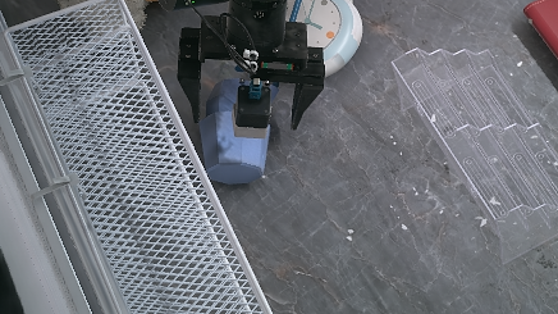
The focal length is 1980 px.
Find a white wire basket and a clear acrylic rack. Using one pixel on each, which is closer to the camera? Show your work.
White wire basket: at (133, 30), depth ~ 155.5 cm
Clear acrylic rack: at (498, 123), depth ~ 193.6 cm
Depths: 155.5 < 193.6
Closer to the camera: white wire basket
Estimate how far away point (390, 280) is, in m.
1.885
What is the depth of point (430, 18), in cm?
203.4
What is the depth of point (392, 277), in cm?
188.6
